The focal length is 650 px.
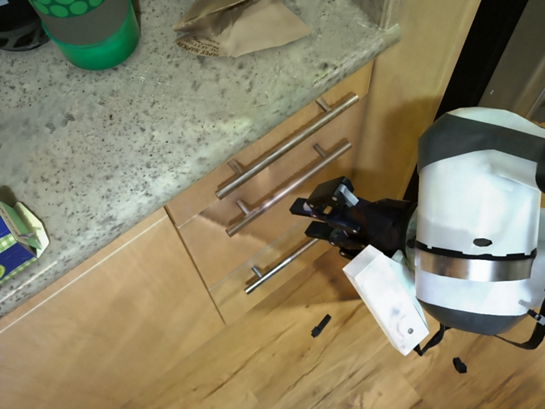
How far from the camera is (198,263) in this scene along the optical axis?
0.930 m

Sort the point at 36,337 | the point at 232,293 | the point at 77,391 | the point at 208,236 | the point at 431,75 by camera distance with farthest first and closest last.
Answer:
the point at 232,293 > the point at 77,391 > the point at 208,236 > the point at 36,337 > the point at 431,75

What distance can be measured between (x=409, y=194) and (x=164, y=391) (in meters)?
0.692

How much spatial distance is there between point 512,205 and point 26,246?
16.38 inches

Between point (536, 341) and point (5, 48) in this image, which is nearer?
point (536, 341)

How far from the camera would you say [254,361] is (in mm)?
1404

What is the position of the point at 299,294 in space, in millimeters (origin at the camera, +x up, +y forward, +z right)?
(-203, 1456, 62)

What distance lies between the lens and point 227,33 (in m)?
0.658

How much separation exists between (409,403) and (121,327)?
0.707 meters

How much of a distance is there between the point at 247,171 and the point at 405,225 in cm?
18.6

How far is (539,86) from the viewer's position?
26.00 inches

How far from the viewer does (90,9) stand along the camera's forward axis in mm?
586

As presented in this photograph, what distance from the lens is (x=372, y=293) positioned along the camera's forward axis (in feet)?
2.027

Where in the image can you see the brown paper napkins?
(223, 30)

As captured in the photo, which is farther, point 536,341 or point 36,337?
point 36,337

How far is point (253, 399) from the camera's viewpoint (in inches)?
54.08

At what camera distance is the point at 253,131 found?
651mm

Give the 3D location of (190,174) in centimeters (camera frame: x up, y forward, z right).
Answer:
(3.0, 63.4, -8.1)
